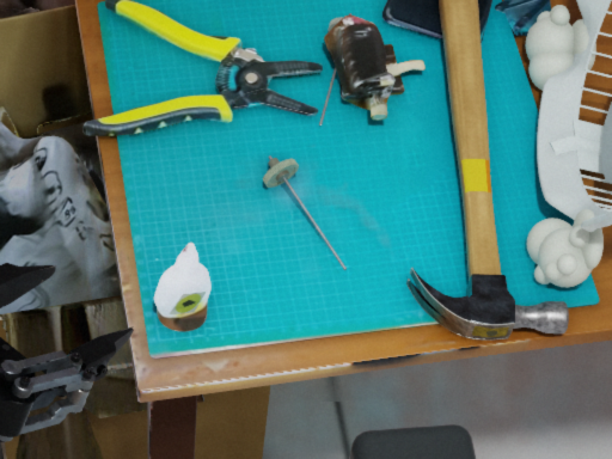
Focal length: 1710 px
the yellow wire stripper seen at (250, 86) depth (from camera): 1.22 metres
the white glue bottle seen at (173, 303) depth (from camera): 1.09 metres
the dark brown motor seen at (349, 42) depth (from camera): 1.21 metres
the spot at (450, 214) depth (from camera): 1.18 metres
